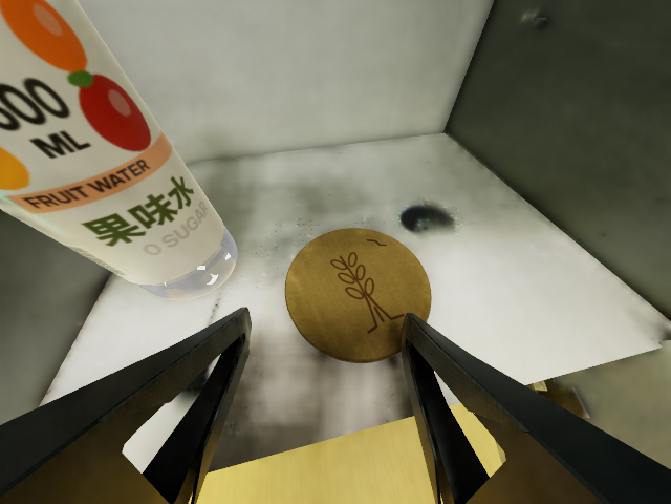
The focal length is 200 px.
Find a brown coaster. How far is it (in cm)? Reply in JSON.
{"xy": [329, 292], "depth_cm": 12.9}
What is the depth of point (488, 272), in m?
0.147
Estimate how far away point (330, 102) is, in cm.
22.8
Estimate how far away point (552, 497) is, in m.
0.035
